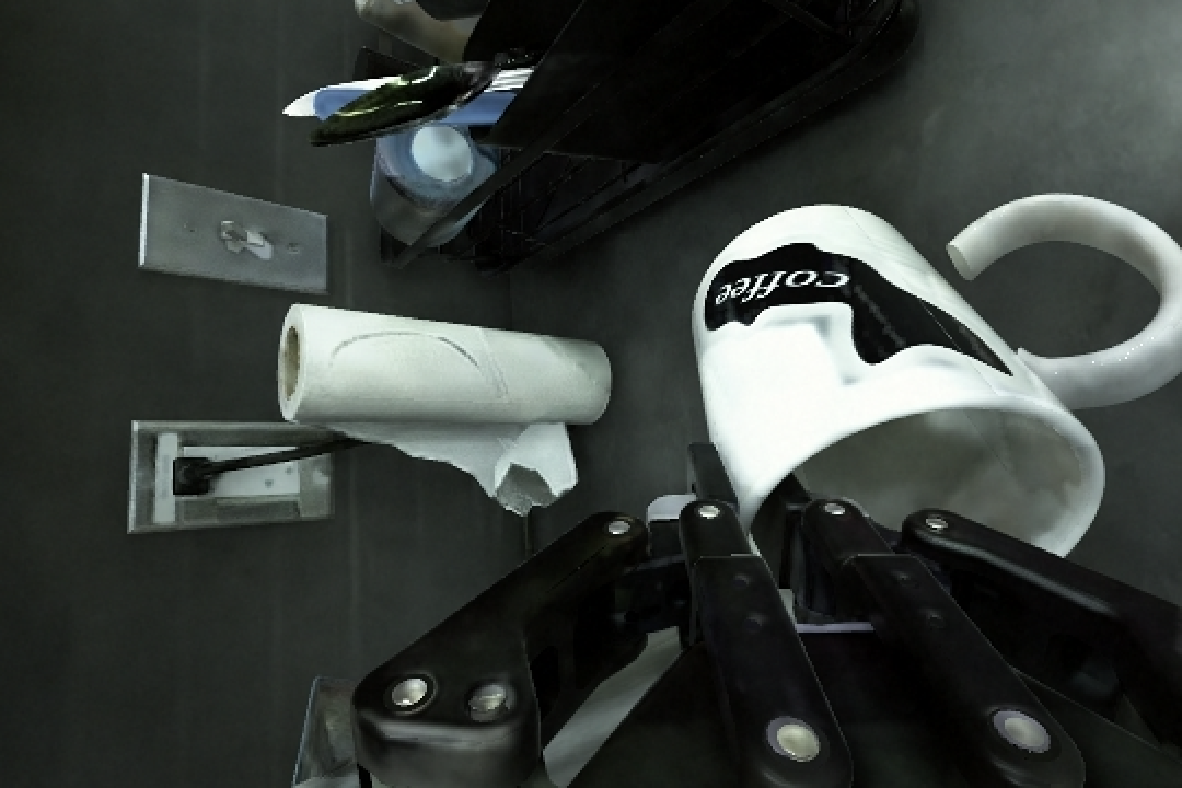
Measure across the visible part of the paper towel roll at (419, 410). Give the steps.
Real size ≈ 18.6 cm
Opposite edges: (278, 392), (572, 430)
Apparent size = √((572 − 278)² + (430 − 392)²) = 296 px
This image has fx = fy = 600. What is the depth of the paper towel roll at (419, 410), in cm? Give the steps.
Distance from the camera = focal length × real size / apparent size = 600 × 18.6 / 296 = 37.7 cm
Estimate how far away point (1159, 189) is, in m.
0.217
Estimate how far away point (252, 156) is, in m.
0.443
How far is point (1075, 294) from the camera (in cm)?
23.4
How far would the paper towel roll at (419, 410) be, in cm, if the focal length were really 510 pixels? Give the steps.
Distance from the camera = focal length × real size / apparent size = 510 × 18.6 / 296 = 32.0 cm
